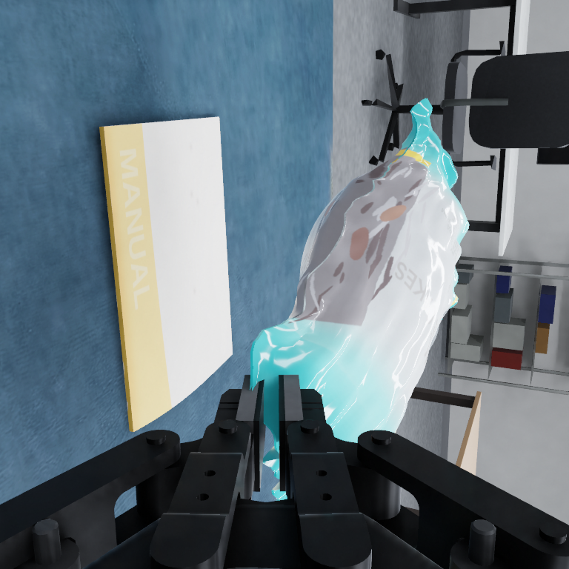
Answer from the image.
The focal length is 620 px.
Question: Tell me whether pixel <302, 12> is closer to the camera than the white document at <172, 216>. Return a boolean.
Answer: false

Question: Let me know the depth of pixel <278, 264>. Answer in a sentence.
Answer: That's 0.652 meters.

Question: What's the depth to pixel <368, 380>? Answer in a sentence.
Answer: It's roughly 0.255 meters from the lens.

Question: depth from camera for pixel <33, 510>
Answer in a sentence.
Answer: It's roughly 0.130 meters from the lens.

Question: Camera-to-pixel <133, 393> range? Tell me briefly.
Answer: Roughly 0.432 meters from the viewpoint.

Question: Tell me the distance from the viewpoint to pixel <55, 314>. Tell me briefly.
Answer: About 0.363 meters.

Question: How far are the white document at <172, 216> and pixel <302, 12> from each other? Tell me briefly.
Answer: ~0.322 meters

